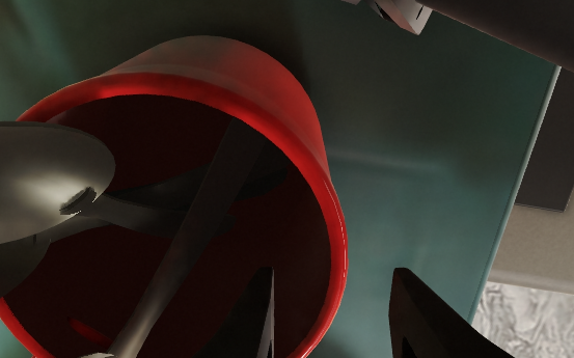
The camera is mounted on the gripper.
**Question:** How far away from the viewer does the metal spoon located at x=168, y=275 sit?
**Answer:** 15.1 cm

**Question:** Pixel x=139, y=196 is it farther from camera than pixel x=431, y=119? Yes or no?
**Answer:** No

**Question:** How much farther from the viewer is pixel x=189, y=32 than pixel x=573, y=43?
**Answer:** 9.8 cm

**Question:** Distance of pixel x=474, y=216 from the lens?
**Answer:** 22.4 cm

